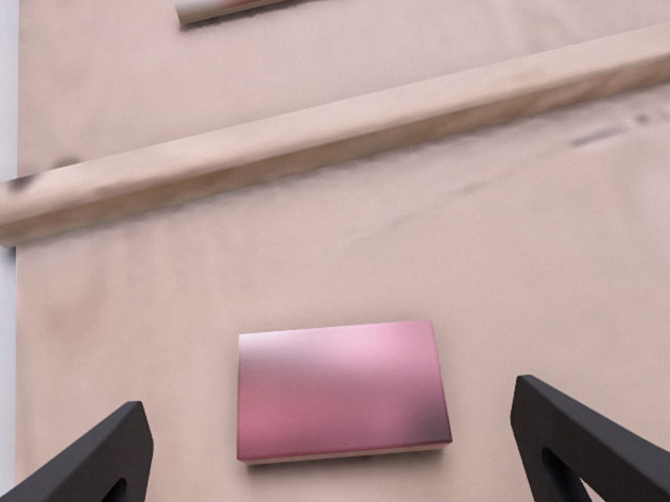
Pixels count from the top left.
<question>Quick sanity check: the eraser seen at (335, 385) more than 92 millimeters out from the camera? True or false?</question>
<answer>True.</answer>
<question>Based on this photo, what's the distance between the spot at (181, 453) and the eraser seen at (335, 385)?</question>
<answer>50 millimeters.</answer>
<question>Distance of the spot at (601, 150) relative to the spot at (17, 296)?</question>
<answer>222 millimeters.</answer>
